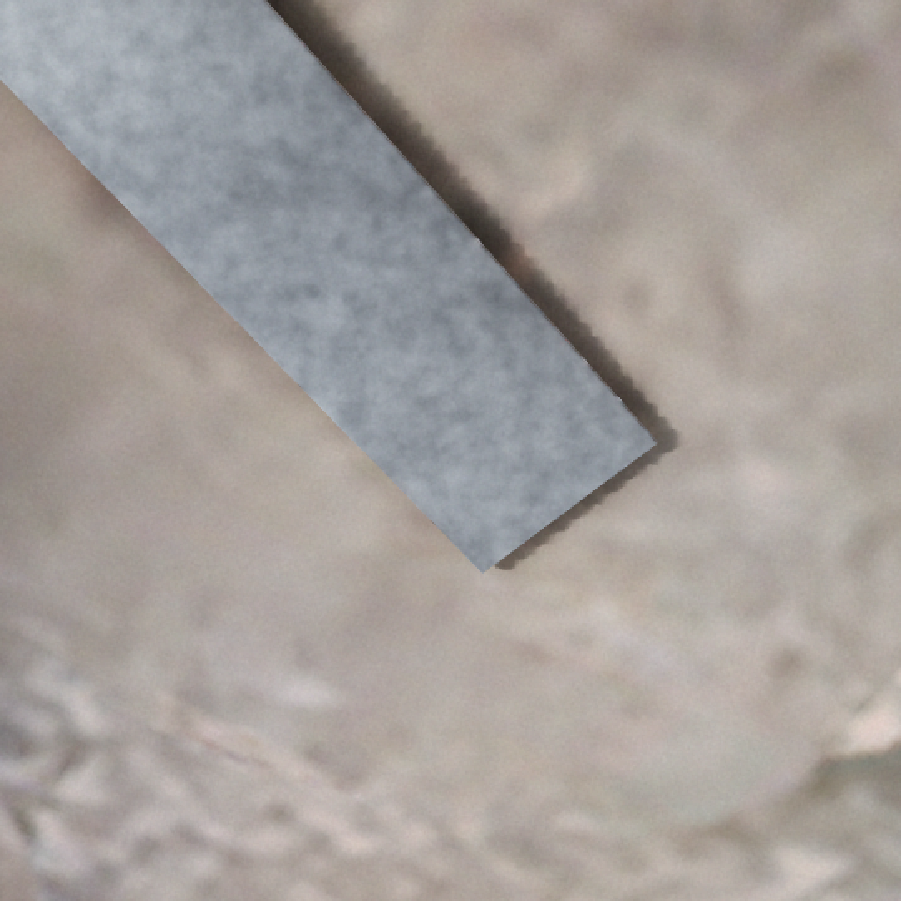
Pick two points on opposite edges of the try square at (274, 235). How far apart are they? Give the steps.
True size ≈ 2.5 cm
Opposite edges: (212, 296), (382, 131)
Apparent size = sqrt((382 - 212)^2 + (296 - 131)^2) = 237 px
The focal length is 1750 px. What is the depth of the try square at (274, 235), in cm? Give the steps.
Distance from the camera = focal length * true size / apparent size = 1750 * 2.5 / 237 = 18.5 cm
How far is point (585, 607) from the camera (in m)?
0.205
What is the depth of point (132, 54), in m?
0.173
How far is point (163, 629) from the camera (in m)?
0.208
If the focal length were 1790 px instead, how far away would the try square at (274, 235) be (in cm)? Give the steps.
Distance from the camera = focal length * true size / apparent size = 1790 * 2.5 / 237 = 18.9 cm
